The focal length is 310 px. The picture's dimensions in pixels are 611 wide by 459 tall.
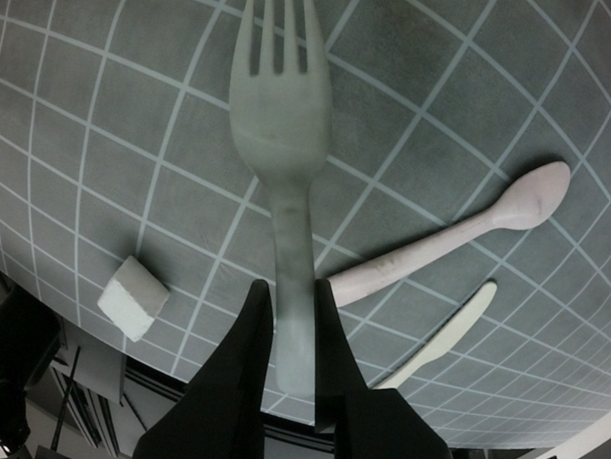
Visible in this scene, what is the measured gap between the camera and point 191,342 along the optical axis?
21.0 cm

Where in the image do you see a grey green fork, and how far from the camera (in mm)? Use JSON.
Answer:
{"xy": [293, 153], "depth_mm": 76}

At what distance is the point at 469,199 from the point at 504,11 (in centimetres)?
9.2

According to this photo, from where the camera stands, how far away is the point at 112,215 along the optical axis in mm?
156

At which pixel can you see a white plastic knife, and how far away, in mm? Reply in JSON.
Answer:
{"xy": [465, 315], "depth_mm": 175}

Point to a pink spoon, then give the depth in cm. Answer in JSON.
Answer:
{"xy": [536, 185], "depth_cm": 12.1}

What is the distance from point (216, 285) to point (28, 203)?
5.88 inches

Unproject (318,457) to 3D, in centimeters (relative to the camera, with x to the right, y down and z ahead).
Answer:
(2.3, 42.1, 47.2)

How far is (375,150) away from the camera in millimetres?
131

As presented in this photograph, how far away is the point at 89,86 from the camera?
0.388 feet

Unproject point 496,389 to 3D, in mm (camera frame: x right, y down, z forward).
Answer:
(184, 156, 236)

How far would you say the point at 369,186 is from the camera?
14.0 centimetres

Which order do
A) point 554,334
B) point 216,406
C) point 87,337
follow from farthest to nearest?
point 87,337 → point 554,334 → point 216,406

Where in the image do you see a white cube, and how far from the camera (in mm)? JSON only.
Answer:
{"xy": [123, 300], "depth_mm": 153}

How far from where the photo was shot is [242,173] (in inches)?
5.52

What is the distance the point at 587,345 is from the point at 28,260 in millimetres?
516

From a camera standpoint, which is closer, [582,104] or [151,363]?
[582,104]

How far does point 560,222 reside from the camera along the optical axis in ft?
0.463

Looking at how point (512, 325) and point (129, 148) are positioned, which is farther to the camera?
point (512, 325)

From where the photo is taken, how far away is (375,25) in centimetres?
10.3

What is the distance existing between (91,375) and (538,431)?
65.5cm
